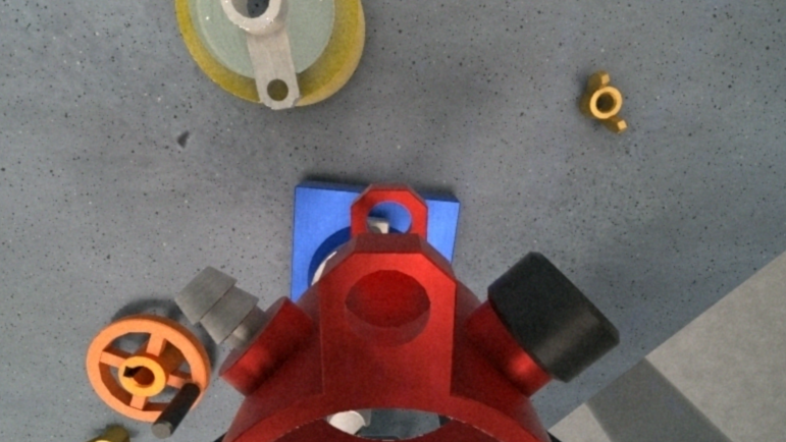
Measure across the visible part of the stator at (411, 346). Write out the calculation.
True size ≈ 7.6 cm
Edges: (233, 346), (616, 346)
Size in the image = 616 − 233 = 383 px
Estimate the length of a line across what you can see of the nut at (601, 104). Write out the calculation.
True size ≈ 4.1 cm
Edges: (588, 83), (619, 133)
Size in the image = √((619 − 588)² + (133 − 83)²) = 59 px
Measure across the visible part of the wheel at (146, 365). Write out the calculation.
True size ≈ 9.4 cm
Edges: (99, 333), (198, 401)
Size in the image = √((198 − 99)² + (401 − 333)²) = 120 px
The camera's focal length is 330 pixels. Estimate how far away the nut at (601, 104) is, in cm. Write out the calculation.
Distance = focal length × true size / size in the image = 330 × 4.1 / 59 = 22.9 cm
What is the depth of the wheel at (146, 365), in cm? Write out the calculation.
Distance = focal length × true size / size in the image = 330 × 9.4 / 120 = 25.9 cm
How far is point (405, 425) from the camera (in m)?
0.305
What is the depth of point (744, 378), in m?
1.149
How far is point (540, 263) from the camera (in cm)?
6.9
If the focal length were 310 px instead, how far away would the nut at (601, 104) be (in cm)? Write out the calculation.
Distance = focal length × true size / size in the image = 310 × 4.1 / 59 = 21.5 cm
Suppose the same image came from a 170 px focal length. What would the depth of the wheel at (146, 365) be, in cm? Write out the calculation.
Distance = focal length × true size / size in the image = 170 × 9.4 / 120 = 13.3 cm
